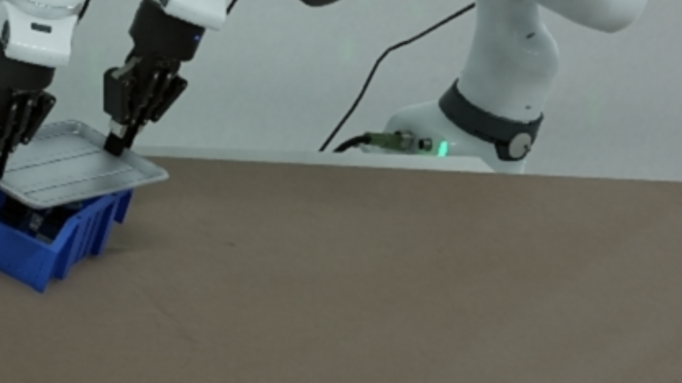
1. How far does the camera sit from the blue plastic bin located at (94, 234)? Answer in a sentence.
I'd estimate 14.7 ft.
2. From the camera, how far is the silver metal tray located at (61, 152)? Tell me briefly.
Roughly 14.7 ft from the viewpoint.
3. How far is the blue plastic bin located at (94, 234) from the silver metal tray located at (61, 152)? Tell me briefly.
About 0.3 ft, straight-line.
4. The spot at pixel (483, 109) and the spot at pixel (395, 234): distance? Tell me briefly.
Roughly 1.3 ft.
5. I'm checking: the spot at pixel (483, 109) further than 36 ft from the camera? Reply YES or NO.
NO
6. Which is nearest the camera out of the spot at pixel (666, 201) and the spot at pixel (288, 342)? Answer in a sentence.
The spot at pixel (288, 342) is in front.
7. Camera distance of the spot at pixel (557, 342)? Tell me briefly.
15.4 ft, roughly.
